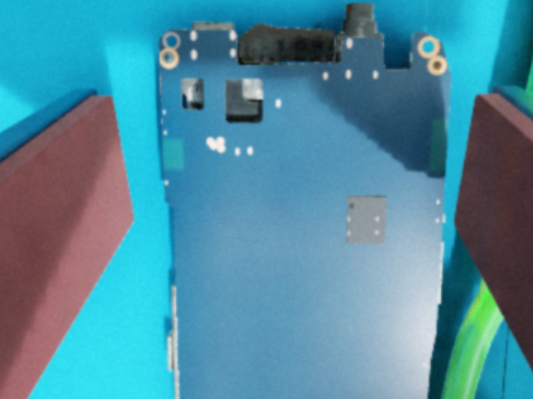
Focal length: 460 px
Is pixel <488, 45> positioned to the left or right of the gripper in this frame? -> right
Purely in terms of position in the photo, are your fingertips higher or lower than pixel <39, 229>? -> higher
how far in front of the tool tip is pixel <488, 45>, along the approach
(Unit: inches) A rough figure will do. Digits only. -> 1
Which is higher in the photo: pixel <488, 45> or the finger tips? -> pixel <488, 45>
